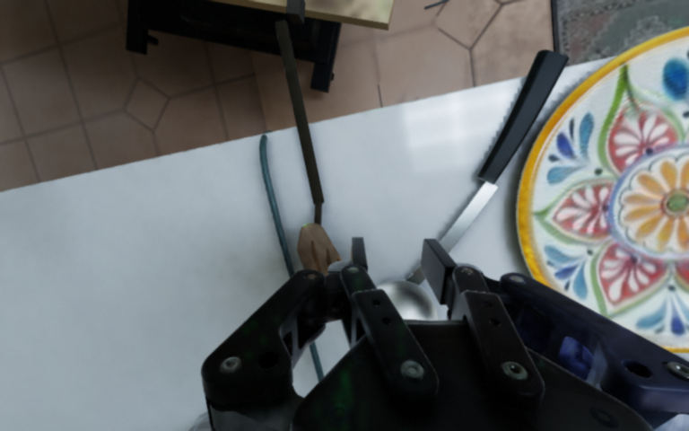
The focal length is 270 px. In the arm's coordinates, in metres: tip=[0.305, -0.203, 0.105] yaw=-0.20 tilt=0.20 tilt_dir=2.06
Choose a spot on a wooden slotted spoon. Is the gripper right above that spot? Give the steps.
Wooden slotted spoon: pixel (309, 239)
Spot straight below the gripper: (387, 222)
Offset right in the picture ≈ -0.068 m
Offset up in the picture ≈ -0.011 m
Picture right, in the arm's axes = (cos(yaw), sin(yaw)) = (cos(-0.20), sin(-0.20)) = (0.980, -0.199)
Picture up, in the arm's axes = (-sin(yaw), cos(yaw)) = (0.199, 0.980)
Move = offset right × picture right + offset up × picture up = -0.068 × (0.980, -0.199) + (-0.011) × (0.199, 0.980) = (-0.069, 0.003) m
Target = tip + move = (0.305, -0.203) + (-0.069, 0.003) = (0.236, -0.200) m
Distance to move = √((-0.069)² + 0.003²) = 0.069 m
Lined up (within 0.02 m)? 0.069 ≥ 0.02, so no
